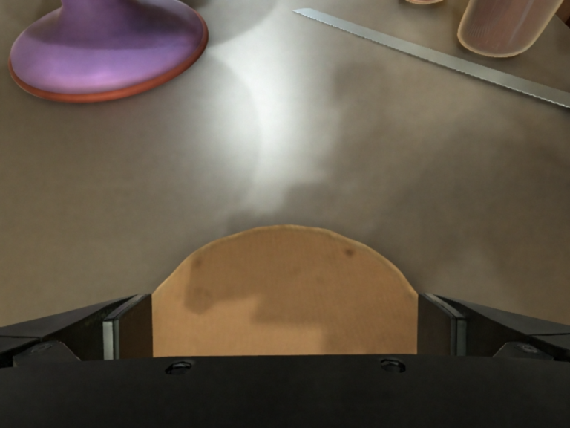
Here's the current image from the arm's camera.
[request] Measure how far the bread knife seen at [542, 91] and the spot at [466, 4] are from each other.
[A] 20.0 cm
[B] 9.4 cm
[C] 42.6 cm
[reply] A
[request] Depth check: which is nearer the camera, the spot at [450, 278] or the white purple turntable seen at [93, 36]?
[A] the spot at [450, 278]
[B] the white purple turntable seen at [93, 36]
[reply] A
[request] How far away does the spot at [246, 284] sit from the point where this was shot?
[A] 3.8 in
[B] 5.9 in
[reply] B
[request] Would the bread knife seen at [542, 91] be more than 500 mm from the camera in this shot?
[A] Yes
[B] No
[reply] B
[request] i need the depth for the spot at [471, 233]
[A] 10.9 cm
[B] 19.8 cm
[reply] B
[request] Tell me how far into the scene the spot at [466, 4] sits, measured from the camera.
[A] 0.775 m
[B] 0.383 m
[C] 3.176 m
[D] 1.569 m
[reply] B
